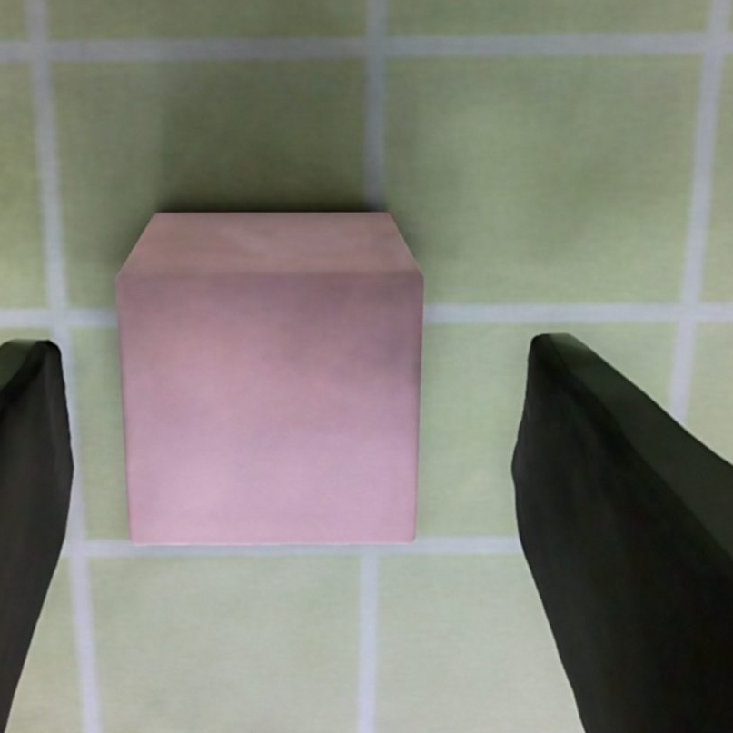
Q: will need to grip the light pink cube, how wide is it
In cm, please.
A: 3.5 cm
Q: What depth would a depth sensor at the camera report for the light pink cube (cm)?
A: 11.0 cm
